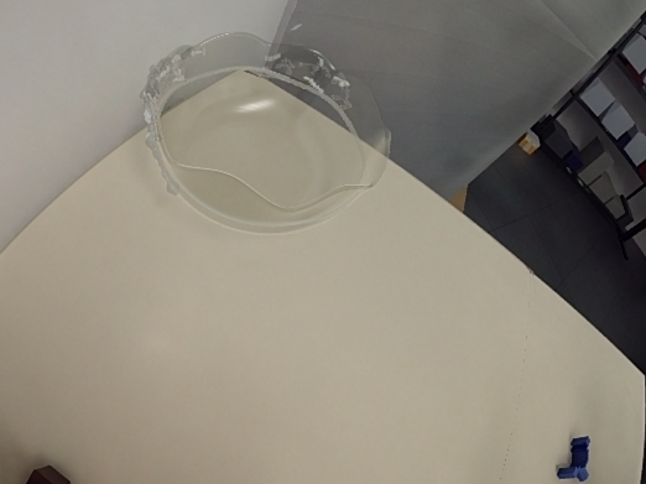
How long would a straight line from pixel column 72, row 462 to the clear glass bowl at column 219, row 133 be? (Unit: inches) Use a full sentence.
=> As the crow flies, pixel column 72, row 462 to the clear glass bowl at column 219, row 133 is 9.8 inches.
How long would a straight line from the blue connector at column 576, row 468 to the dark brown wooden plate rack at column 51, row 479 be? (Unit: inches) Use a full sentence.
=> As the crow flies, the blue connector at column 576, row 468 to the dark brown wooden plate rack at column 51, row 479 is 15.7 inches.
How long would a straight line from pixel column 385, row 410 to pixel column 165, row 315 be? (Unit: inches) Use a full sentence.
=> As the crow flies, pixel column 385, row 410 to pixel column 165, row 315 is 5.9 inches.
